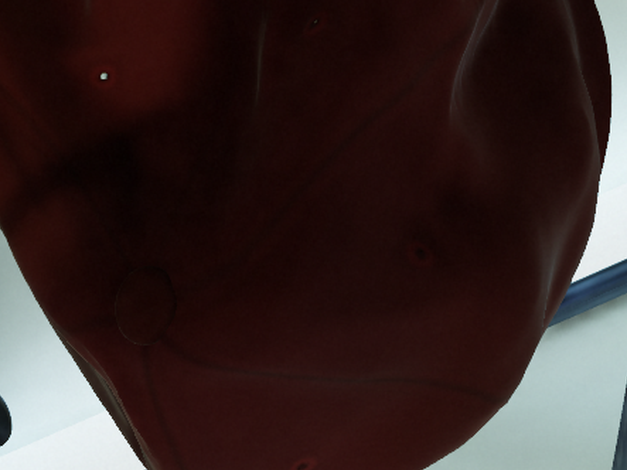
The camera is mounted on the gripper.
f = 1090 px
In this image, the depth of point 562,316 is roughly 552 mm.
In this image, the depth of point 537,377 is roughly 546 mm.
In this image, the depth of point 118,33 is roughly 239 mm.
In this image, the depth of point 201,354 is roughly 195 mm.
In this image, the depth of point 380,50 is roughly 190 mm.
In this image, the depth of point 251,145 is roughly 213 mm.
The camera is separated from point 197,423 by 209 mm.
